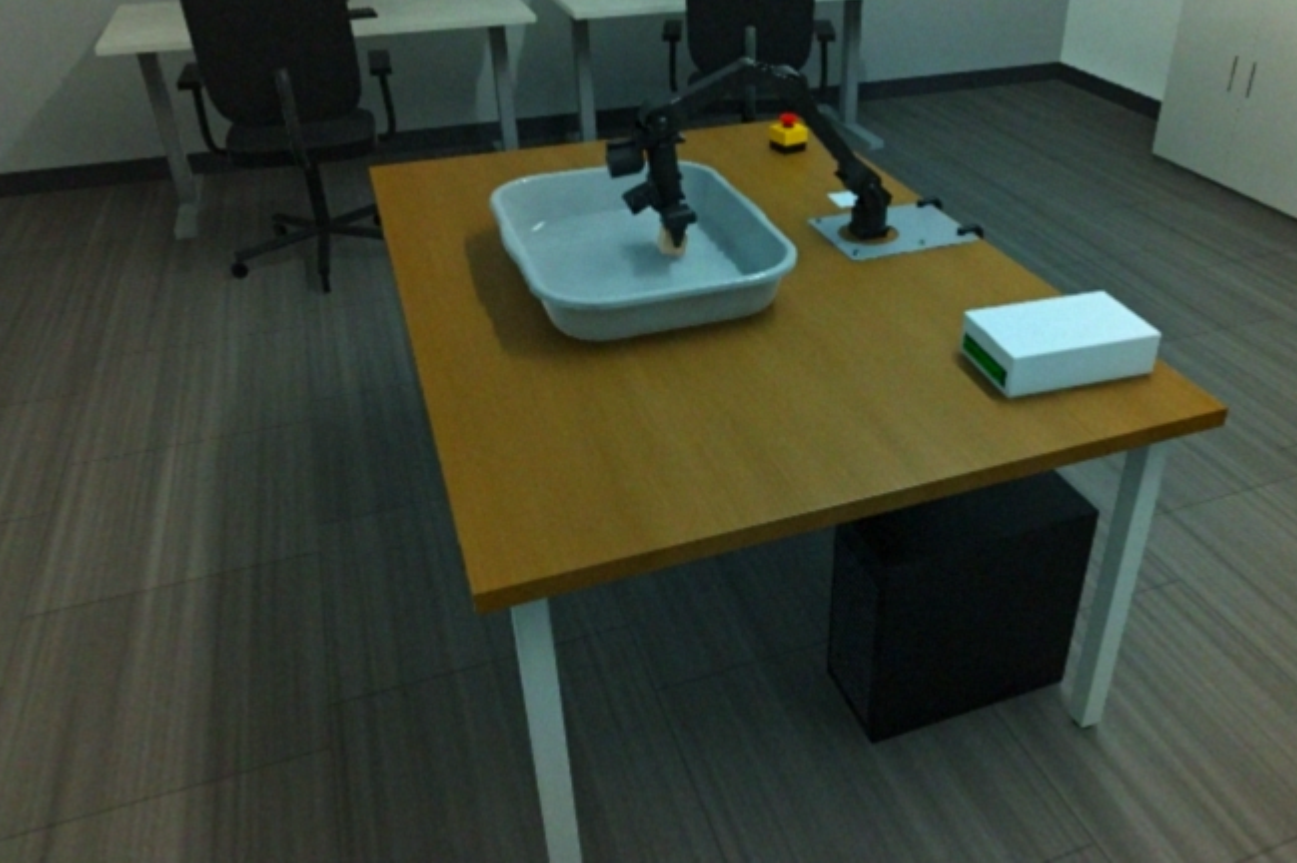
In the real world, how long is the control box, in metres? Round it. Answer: 0.3
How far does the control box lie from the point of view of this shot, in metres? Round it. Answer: 1.7
